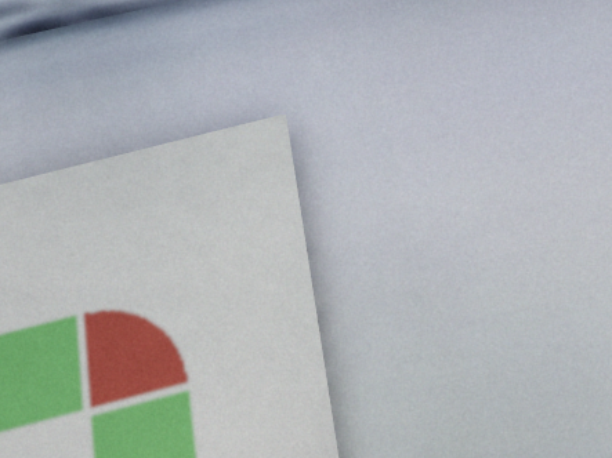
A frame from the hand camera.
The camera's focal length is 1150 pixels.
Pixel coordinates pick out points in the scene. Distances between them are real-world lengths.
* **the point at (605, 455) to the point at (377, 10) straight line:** 6.2 centimetres
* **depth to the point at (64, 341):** 13.3 centimetres
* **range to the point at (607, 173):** 14.0 centimetres
